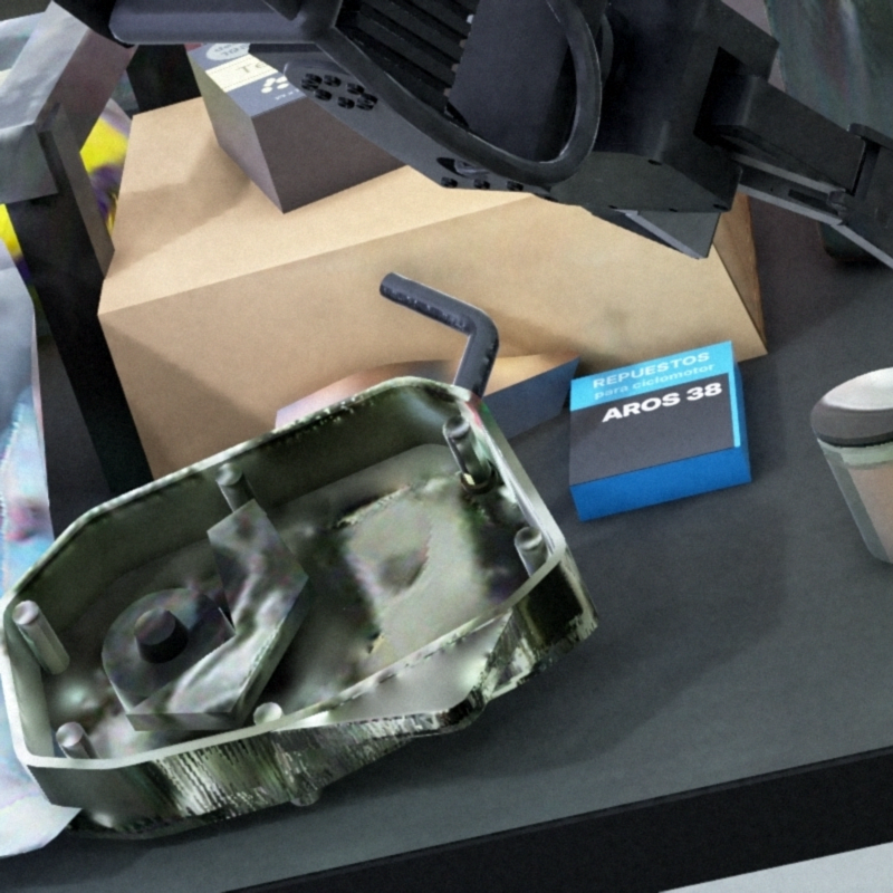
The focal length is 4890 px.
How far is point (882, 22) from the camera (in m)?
1.762
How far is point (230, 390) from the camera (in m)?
1.777
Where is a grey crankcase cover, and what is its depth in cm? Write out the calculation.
Position in the image: (433, 582)
Opposite edges: (48, 802), (506, 440)
Apparent size = √((506 - 48)² + (802 - 440)²) = 584 px
Physical size ≈ 18.9 cm
Distance from the camera = focal length × physical size / apparent size = 4890 × 18.9 / 584 = 158.3 cm
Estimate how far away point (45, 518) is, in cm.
165.5
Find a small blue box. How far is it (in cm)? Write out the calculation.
Position in the image: (626, 421)
Opposite edges: (570, 451), (744, 410)
Apparent size = √((744 - 570)² + (451 - 410)²) = 179 px
Physical size ≈ 6.3 cm
Distance from the camera = focal length × physical size / apparent size = 4890 × 6.3 / 179 = 172.1 cm
